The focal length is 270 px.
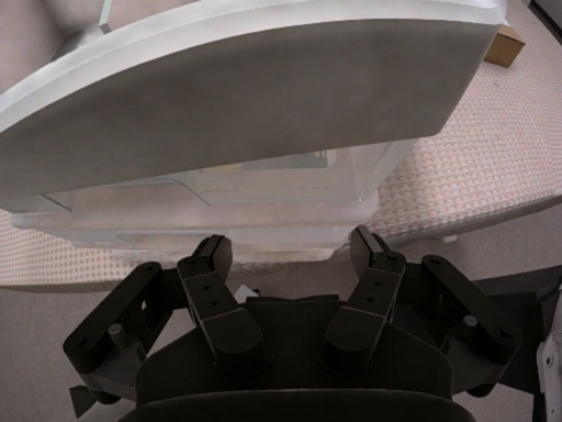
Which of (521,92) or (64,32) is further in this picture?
(521,92)

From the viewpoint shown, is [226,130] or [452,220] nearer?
[226,130]

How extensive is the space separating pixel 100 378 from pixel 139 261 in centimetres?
19.4

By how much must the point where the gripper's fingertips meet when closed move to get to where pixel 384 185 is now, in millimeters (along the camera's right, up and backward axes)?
(92, 42, -90)

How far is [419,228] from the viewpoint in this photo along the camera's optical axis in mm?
230

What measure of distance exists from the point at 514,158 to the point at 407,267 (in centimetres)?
29.0

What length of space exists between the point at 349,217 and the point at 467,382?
72 millimetres

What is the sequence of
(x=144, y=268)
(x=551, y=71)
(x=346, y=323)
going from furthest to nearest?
(x=551, y=71), (x=144, y=268), (x=346, y=323)

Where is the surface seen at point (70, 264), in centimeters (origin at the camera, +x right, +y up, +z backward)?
(-23.0, -5.8, -23.2)

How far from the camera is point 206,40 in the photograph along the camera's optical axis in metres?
0.021

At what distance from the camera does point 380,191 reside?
24.1 centimetres

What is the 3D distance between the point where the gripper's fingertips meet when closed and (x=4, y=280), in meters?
0.401

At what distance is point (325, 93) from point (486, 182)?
0.994 feet

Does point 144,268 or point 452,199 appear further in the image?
point 452,199

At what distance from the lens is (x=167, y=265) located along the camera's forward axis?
229 millimetres

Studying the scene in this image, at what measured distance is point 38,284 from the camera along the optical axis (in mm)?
227

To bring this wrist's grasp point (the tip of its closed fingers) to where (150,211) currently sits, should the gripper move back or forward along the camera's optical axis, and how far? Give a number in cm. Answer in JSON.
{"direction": "back", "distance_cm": 4.8}

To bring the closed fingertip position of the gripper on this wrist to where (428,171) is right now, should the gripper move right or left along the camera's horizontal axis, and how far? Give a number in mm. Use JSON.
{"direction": "right", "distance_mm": 144}

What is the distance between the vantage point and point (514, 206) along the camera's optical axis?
23.0 centimetres

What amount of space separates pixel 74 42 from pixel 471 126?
363 mm

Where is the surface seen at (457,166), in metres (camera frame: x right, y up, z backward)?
(0.188, 0.048, -0.246)

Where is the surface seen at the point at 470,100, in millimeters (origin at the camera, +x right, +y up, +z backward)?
(246, 143, -273)

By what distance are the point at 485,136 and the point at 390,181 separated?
158mm

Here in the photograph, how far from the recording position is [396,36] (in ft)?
0.080

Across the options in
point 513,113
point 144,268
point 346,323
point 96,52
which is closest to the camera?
point 96,52

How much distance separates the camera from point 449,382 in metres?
0.047

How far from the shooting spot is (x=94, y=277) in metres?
0.227
